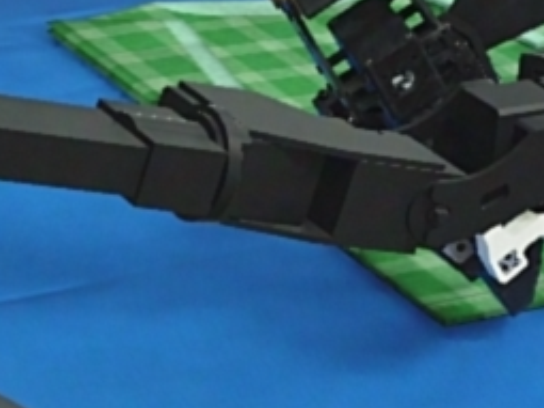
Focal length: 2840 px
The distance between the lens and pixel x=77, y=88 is 161cm.
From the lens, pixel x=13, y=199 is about 146cm away.
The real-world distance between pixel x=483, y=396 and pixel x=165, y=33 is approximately 44cm.
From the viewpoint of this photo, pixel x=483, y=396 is 131cm away.
